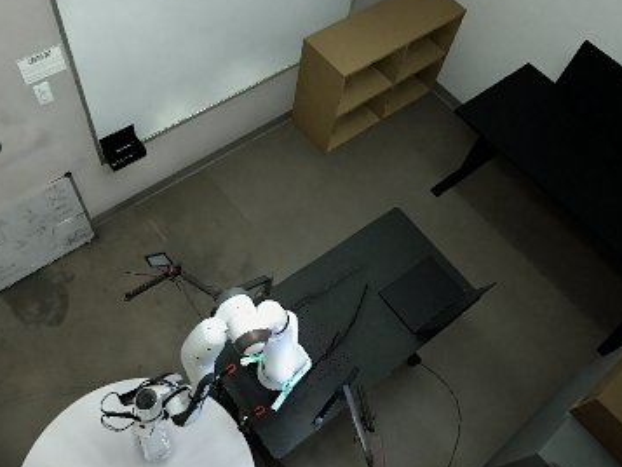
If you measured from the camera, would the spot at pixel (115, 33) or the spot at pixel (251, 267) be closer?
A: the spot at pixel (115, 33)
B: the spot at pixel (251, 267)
A

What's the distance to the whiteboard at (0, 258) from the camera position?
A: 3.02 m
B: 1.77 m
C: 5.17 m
A

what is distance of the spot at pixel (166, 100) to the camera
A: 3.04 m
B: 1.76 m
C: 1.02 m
A

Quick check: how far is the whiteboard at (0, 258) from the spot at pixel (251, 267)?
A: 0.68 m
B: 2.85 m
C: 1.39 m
C

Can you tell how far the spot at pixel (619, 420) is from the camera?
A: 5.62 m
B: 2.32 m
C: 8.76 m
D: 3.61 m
B

